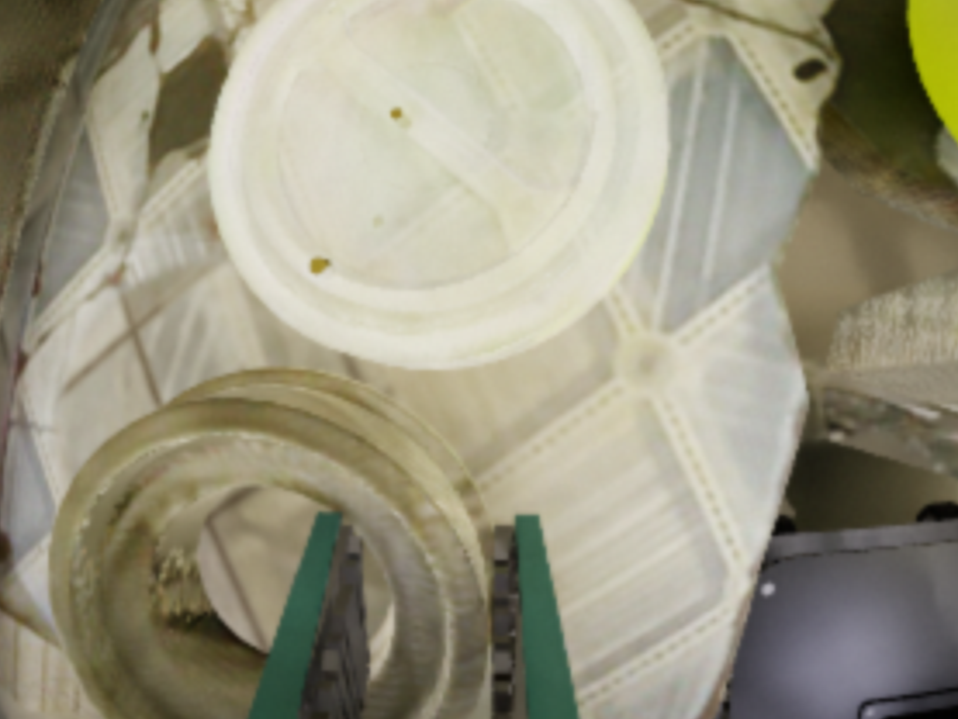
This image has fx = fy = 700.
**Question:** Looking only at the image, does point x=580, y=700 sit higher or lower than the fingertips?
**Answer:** lower

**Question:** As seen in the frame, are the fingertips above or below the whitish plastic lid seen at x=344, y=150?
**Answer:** below

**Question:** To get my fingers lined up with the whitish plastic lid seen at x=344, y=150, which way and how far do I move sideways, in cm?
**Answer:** left 3 centimeters

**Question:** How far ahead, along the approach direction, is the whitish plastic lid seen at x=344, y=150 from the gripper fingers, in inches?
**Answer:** 4 inches

